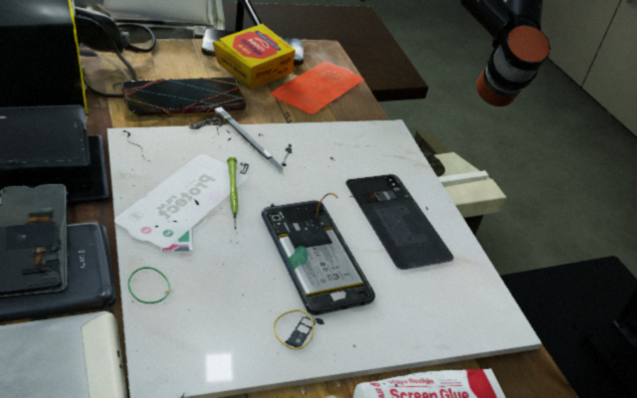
distance from the black phone back cover at (391, 196) to the black tablet at (50, 145) is roughly 41.0 centimetres
The estimated depth of the surface at (326, 72) from the camera is 109.7 centimetres.
For the black phone back cover at (391, 196) versus the large white board at (426, 315), the deeper object is the black phone back cover.
The estimated depth of the white screen protector packet at (172, 196) from the camera is 79.0 centimetres.
